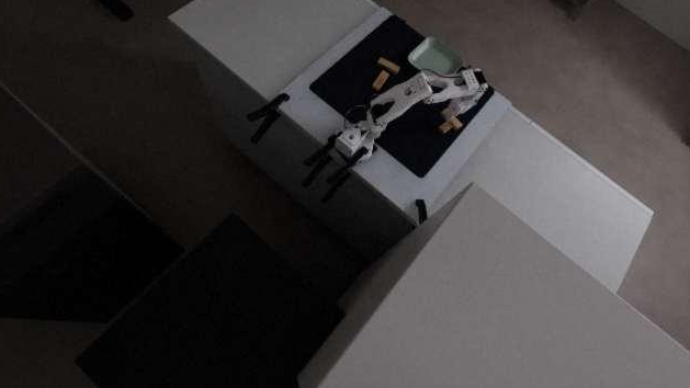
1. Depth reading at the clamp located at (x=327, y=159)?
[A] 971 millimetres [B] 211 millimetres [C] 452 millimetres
A
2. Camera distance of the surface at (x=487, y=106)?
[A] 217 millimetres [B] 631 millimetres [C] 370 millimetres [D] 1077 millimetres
D
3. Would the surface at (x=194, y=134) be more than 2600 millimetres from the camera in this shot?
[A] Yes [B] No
B
